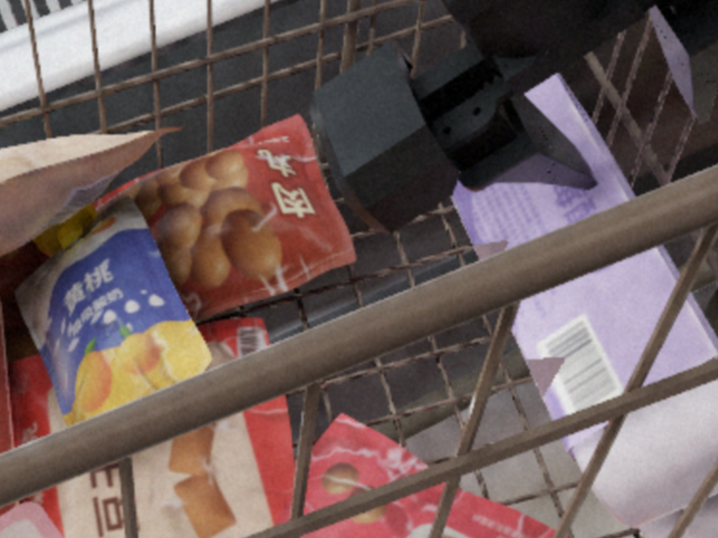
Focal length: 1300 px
Tell me how far into the scene the spot at [609, 333] sits, measured from the camera.
[a] 242 millimetres
[b] 922 millimetres
[c] 473 millimetres
c
How far away from the viewer does the spot at [300, 214] sit?
[a] 621 millimetres
[b] 295 millimetres
[c] 67 millimetres
[d] 141 millimetres
a
What's the z-distance of the spot at [6, 220] from the camera?
[a] 553 millimetres
[b] 275 millimetres
a
